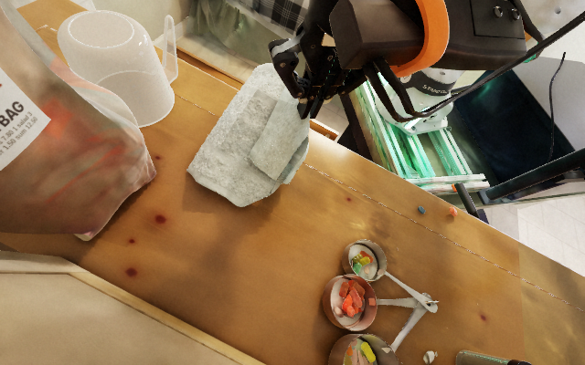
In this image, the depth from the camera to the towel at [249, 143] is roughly 36.2 centimeters.
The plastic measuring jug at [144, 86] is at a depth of 35.4 centimeters.
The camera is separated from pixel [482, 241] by 47.1 centimeters.
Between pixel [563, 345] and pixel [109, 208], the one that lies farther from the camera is pixel [563, 345].
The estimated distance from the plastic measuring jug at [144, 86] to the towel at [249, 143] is 17.4 centimeters.
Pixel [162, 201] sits 35.9 centimeters from the camera.
